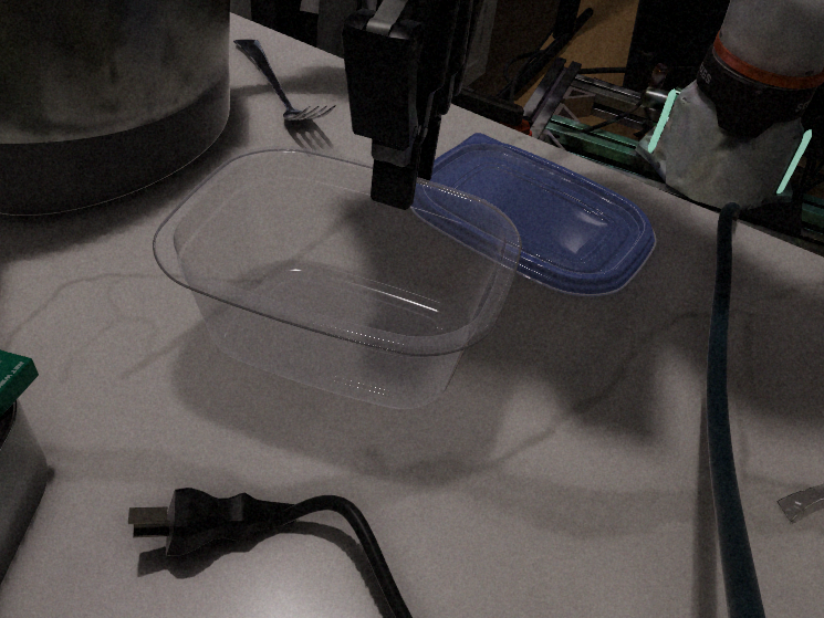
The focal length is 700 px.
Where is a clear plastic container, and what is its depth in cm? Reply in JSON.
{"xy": [341, 263], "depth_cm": 39.1}
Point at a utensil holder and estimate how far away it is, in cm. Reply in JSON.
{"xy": [13, 29], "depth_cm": 32.0}
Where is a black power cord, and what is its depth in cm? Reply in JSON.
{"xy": [211, 516], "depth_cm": 26.4}
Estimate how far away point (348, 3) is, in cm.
130.0
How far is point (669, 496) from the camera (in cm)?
32.2
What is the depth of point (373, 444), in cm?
31.8
